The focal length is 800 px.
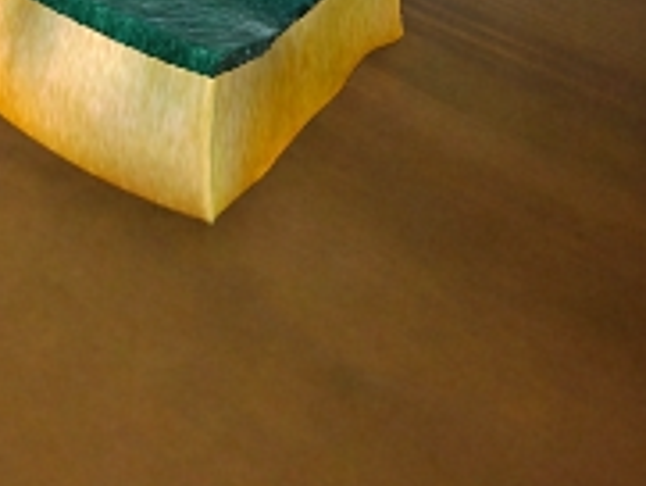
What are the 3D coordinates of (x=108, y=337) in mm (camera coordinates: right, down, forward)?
(-33, 14, 118)

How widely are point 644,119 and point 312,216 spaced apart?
0.314ft

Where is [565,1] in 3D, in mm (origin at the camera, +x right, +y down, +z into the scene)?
(66, -68, 238)

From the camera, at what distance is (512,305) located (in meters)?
0.147

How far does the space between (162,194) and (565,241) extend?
78mm

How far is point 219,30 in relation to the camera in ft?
0.427

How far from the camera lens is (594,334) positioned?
148 millimetres

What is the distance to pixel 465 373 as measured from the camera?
13.4 centimetres

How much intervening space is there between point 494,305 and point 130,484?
7.1 cm

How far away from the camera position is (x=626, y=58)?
0.222 metres

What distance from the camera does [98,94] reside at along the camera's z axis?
0.412 ft

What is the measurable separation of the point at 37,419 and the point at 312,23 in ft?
0.323

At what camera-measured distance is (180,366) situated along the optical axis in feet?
0.389

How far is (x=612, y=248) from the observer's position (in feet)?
0.543

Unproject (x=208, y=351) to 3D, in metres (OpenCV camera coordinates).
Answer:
(-0.018, 0.016, 0.122)

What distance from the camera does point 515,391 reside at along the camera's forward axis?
0.134 m
